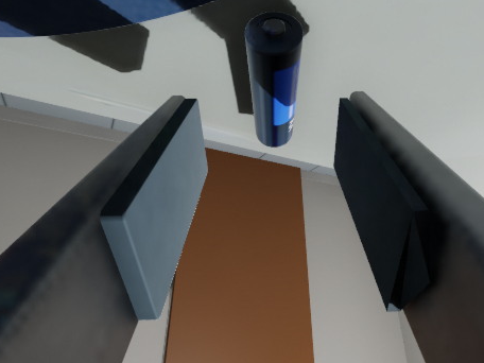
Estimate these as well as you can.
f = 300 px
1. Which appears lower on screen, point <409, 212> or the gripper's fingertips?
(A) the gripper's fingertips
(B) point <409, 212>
B
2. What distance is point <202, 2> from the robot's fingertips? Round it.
0.04 m
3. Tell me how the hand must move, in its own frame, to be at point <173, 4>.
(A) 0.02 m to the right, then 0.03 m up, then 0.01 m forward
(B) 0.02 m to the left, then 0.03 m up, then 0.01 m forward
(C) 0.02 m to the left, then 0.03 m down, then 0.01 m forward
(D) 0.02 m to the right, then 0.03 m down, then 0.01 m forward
B
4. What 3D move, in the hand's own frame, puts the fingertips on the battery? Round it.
0.00 m to the right, then 0.00 m up, then 0.01 m forward
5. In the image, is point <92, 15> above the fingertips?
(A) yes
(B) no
A
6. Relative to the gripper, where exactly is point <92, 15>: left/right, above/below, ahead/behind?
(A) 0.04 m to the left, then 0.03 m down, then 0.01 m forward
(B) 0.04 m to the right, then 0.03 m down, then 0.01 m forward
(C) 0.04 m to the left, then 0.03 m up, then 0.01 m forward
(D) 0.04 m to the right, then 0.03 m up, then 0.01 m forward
C
